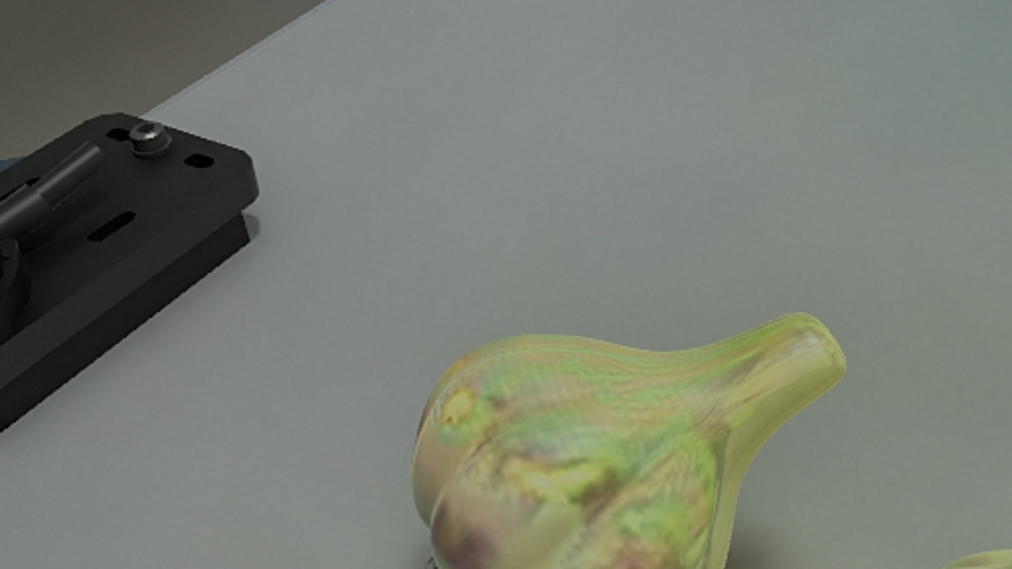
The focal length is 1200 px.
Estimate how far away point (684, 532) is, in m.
0.20
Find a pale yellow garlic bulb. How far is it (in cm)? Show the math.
Pixel: (641, 457)
Opposite edges: (411, 468), (768, 439)
Size in pixels = √((768 − 411)² + (468 − 439)²) = 358 px
True size ≈ 6.2 cm
Distance from the camera = focal length × true size / size in pixels = 1200 × 6.2 / 358 = 20.8 cm
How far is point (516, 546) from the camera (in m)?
0.19
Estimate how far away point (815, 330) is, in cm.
20.0
